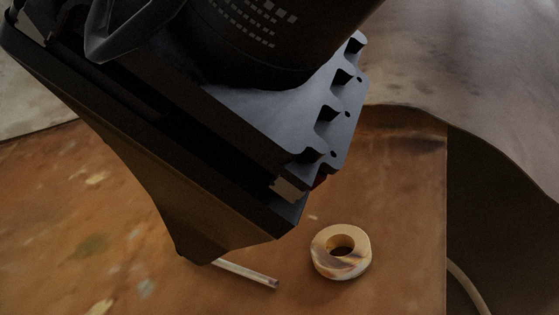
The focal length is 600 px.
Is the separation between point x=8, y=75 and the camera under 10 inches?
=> No.
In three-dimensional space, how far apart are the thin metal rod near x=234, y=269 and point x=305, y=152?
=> Roughly 5.2 inches.
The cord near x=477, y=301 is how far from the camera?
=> Roughly 13.2 inches.
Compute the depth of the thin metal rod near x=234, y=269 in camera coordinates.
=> Roughly 11.2 inches.
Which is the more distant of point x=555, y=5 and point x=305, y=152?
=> Point x=555, y=5.
